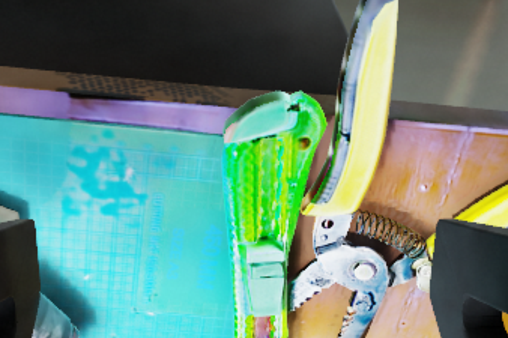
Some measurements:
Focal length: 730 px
To reach the yellow-handled wire stripper located at (365, 36), the hand has to go right.
The large green utility knife located at (272, 185) lies to the gripper's right.
Viewed through the wrist-mounted camera, the yellow-handled wire stripper located at (365, 36) is displaced vertically from the gripper's boresight by 1 centimetre up.
The forward distance from the fingertips along the gripper's axis to the large green utility knife located at (272, 185) is 14 centimetres.
The yellow-handled wire stripper located at (365, 36) is at a depth of 23 centimetres.
The gap between the jaw tips and the surface at (209, 274) is about 18 centimetres.
With respect to the fingers, the surface at (374, 235) is located on the right.
